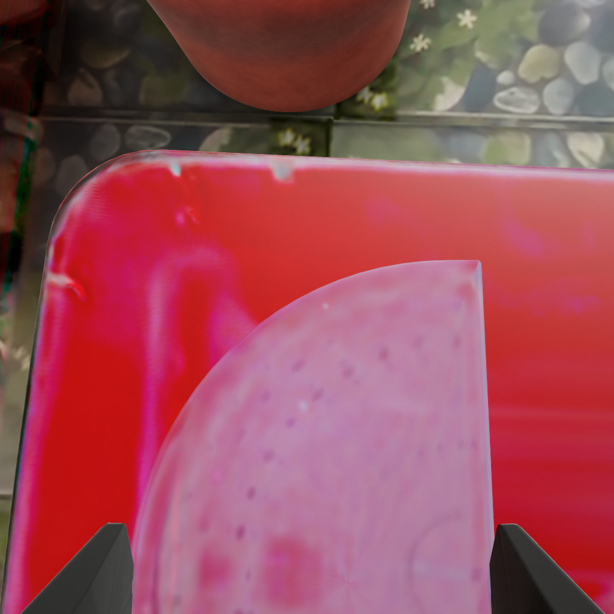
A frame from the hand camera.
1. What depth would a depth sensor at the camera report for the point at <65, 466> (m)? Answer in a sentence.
It's about 0.183m away.
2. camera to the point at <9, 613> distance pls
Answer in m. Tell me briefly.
0.175m from the camera.
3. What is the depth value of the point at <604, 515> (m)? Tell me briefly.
Somewhere near 0.180m.
